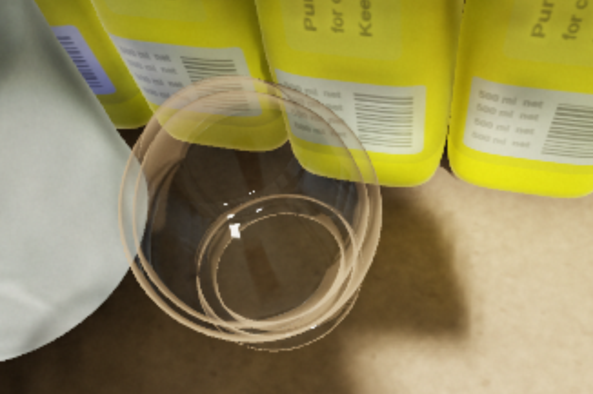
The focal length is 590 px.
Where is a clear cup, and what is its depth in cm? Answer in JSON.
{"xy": [259, 255], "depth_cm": 13.8}
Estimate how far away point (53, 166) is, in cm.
16.4
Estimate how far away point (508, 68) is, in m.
0.164
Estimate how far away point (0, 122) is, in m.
0.143
